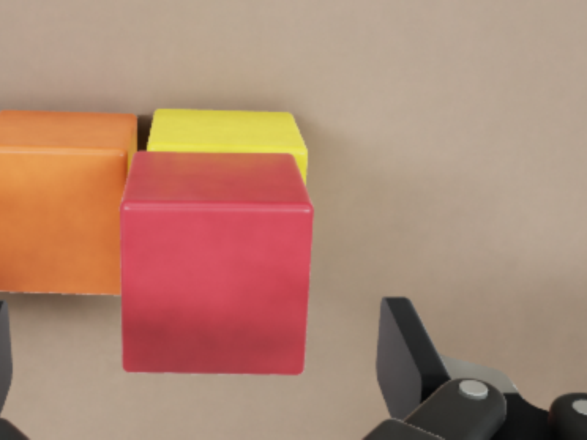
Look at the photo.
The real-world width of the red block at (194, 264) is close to 49 millimeters.
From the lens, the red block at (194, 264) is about 230 millimeters away.
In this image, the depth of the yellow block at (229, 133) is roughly 287 millimeters.
